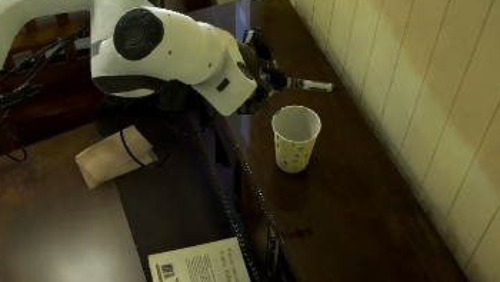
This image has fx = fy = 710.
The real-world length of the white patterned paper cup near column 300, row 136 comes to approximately 0.4 feet.
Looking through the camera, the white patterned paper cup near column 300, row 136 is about 4.5 feet away.
